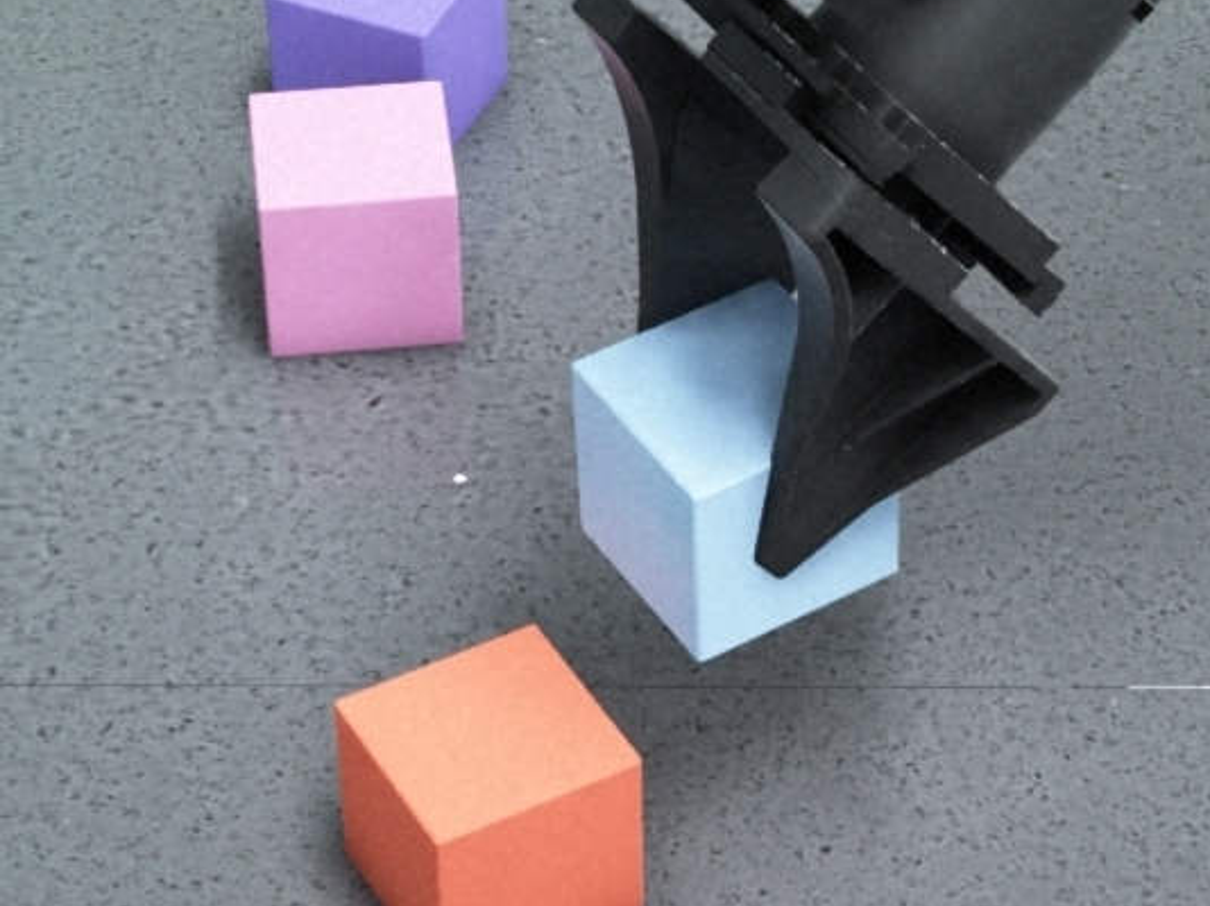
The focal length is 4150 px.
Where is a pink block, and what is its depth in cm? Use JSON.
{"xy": [372, 284], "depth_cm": 116.5}
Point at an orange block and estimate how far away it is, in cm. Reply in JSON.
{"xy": [431, 759], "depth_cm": 98.8}
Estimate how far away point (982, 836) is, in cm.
104.4
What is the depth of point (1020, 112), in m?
0.917
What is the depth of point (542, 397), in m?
1.168
